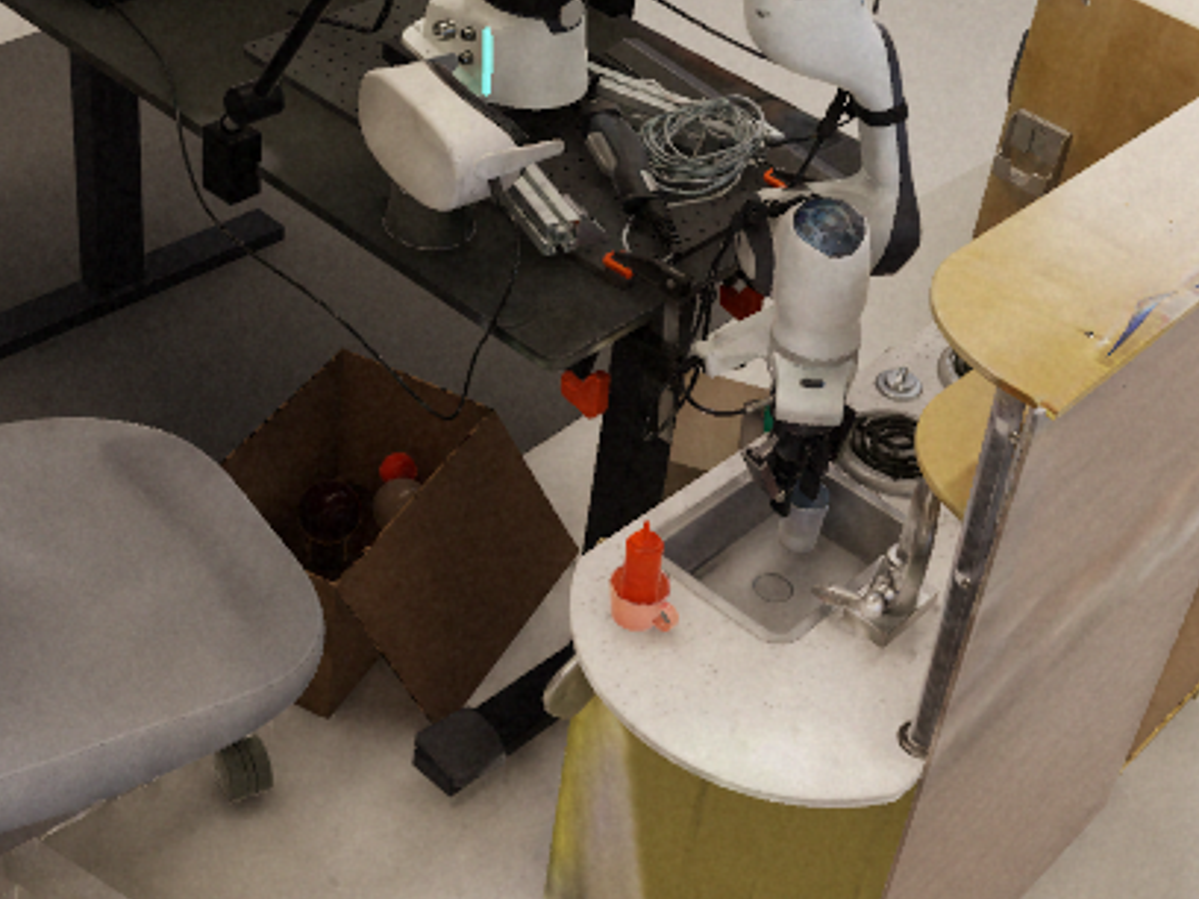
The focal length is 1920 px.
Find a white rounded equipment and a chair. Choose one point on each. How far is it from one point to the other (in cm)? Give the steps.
White rounded equipment: at (415, 118), depth ≈ 187.0 cm
Chair: at (124, 659), depth ≈ 175.6 cm
Gap in the image plane ≈ 56.2 cm
Depth gap = 187.0 - 175.6 = 11.4 cm
Total distance = √(gap in the image plane² + depth gap²) = √(56.2² + 11.4²) = 57.3 cm
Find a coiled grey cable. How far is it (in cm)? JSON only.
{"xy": [747, 133], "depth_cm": 213.0}
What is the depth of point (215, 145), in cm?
202.0
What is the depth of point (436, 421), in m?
2.571
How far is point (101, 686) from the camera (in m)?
1.727
